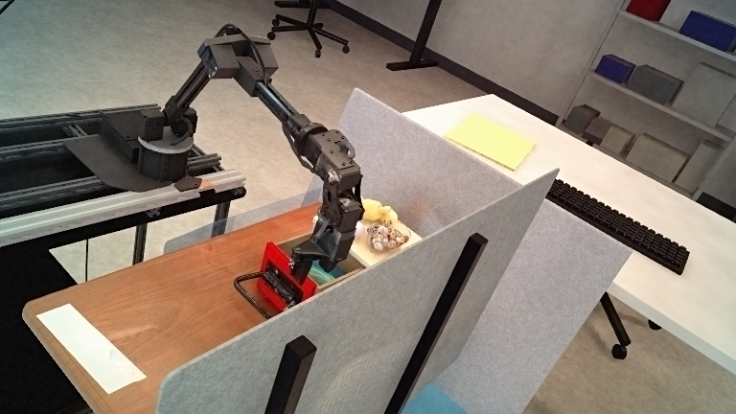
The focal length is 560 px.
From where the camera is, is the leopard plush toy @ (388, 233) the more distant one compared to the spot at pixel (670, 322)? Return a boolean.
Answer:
false
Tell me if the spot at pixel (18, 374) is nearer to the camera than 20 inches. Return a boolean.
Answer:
false
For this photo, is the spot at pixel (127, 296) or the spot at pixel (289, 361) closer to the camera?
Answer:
the spot at pixel (289, 361)
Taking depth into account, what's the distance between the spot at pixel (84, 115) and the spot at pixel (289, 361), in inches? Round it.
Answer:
35 inches
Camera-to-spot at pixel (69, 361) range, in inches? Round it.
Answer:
28 inches
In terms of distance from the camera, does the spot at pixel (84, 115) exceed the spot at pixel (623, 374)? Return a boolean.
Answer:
false
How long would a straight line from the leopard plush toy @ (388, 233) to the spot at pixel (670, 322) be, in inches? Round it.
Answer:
24 inches
